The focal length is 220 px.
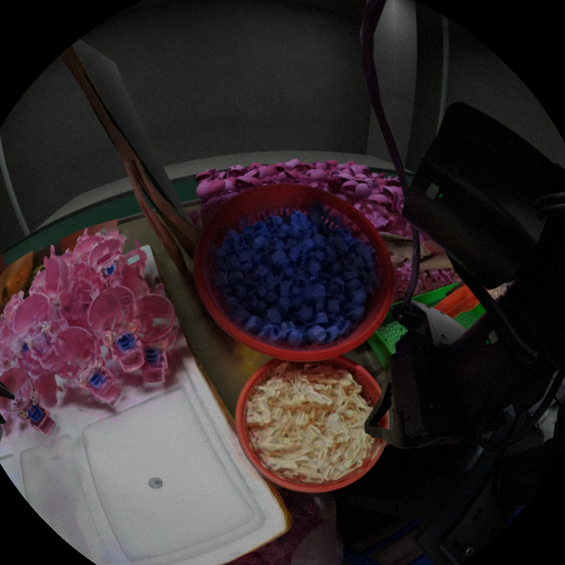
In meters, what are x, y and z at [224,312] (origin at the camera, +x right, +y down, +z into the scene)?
(-0.061, 0.031, 0.230)

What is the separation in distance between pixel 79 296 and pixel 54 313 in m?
0.185

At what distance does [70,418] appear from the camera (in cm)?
13.2

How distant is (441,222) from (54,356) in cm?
29.5

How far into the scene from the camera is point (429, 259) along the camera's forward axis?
0.387 m

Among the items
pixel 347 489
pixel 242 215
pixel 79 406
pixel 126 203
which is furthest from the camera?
pixel 126 203

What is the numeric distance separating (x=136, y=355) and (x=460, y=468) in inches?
38.88

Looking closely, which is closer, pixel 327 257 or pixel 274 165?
pixel 327 257

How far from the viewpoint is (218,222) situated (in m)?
0.256

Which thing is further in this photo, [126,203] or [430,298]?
[126,203]

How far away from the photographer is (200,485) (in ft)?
0.391

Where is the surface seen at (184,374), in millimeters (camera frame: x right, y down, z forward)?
(-99, 92, 196)

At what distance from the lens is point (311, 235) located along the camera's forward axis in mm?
289

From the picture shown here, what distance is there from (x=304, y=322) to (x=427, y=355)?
0.469 ft

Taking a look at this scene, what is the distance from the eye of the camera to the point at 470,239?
0.067m

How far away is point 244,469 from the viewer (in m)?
0.129

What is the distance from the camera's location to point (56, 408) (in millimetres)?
136

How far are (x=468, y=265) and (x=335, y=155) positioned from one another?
183.8cm

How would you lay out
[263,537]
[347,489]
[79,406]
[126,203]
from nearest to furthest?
[263,537] → [79,406] → [347,489] → [126,203]

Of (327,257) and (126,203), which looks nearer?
(327,257)

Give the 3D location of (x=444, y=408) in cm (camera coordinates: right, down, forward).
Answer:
(8.6, 6.4, 8.2)

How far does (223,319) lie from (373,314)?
0.522 feet

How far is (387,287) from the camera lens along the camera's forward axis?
0.240 m
